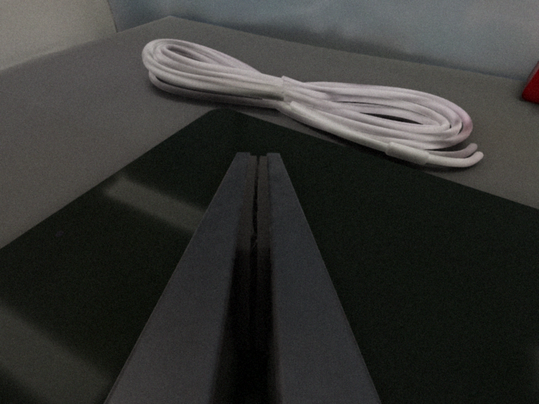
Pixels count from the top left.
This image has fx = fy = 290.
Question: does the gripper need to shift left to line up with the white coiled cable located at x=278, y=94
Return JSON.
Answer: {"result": false}

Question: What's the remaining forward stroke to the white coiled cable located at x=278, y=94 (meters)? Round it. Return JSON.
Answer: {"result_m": 0.08}

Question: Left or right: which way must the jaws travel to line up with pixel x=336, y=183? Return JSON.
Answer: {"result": "right"}

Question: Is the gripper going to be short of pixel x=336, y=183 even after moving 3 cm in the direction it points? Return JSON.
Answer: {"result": false}

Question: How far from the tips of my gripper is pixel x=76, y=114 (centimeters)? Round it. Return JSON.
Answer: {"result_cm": 12}

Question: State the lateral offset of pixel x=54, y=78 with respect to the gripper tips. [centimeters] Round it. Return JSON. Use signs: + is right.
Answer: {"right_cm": -13}

